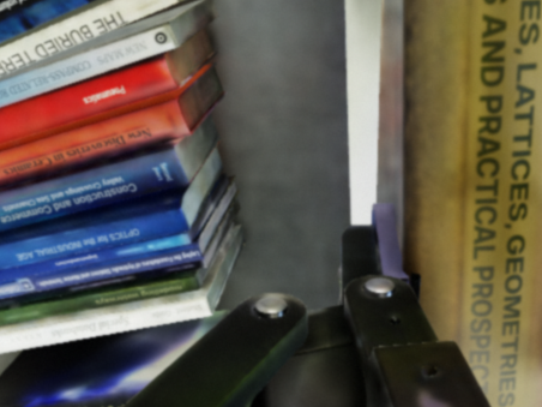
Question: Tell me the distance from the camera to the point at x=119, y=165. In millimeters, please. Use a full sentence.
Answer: The camera sees the point at x=119, y=165 at a depth of 595 mm.

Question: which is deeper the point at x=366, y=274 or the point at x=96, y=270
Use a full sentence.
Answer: In terms of distance to the camera, between the point at x=366, y=274 and the point at x=96, y=270 the larger belongs to the point at x=96, y=270.

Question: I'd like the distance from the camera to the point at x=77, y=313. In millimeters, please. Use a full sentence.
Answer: The z-distance from the camera to the point at x=77, y=313 is 645 mm.

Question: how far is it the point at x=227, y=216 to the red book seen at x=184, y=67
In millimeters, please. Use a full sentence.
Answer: The vector from the point at x=227, y=216 to the red book seen at x=184, y=67 has a length of 159 mm.

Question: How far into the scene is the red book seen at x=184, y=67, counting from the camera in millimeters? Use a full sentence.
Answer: The depth of the red book seen at x=184, y=67 is 620 mm.

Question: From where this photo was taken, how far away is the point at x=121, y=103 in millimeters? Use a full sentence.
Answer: Looking through the camera, the point at x=121, y=103 is about 593 mm away.

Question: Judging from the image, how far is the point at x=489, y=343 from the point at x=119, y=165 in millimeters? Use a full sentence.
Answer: The real-world distance between the point at x=489, y=343 and the point at x=119, y=165 is approximately 495 mm.

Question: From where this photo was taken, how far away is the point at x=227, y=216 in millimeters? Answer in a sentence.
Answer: The distance from the camera to the point at x=227, y=216 comes out to 711 mm.

